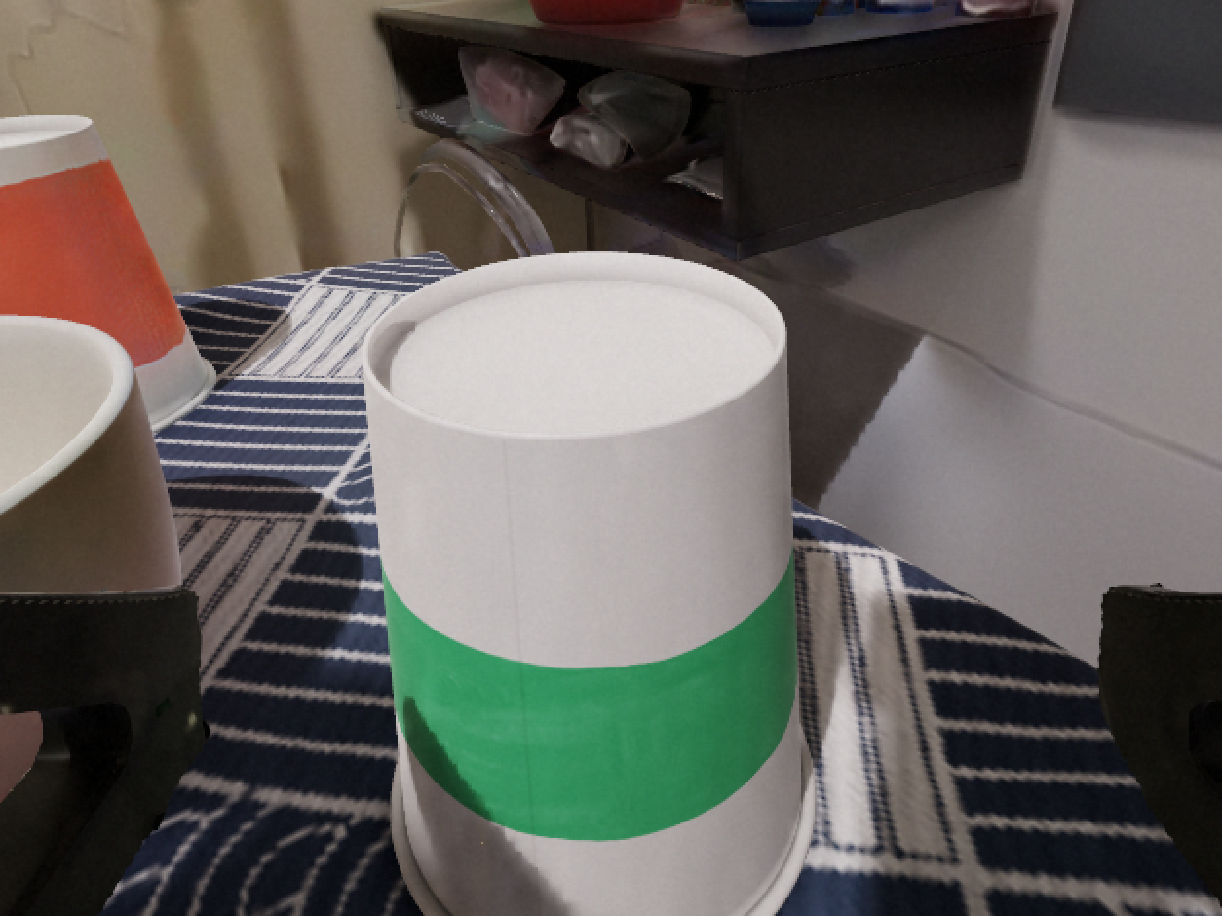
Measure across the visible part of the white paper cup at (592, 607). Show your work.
True size ~ 5.5 cm
Edge pixels: (386, 620), (794, 595)
Size in pixels = sqrt((794 - 386)**2 + (620 - 595)**2) = 409 px
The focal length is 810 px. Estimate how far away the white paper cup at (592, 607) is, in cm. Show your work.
Distance from the camera = focal length * true size / size in pixels = 810 * 5.5 / 409 = 10.9 cm
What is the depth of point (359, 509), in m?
0.22
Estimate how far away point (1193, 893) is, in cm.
12.5
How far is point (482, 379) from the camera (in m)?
0.10
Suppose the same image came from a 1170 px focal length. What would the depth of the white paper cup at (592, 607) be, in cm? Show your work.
Distance from the camera = focal length * true size / size in pixels = 1170 * 5.5 / 409 = 15.7 cm
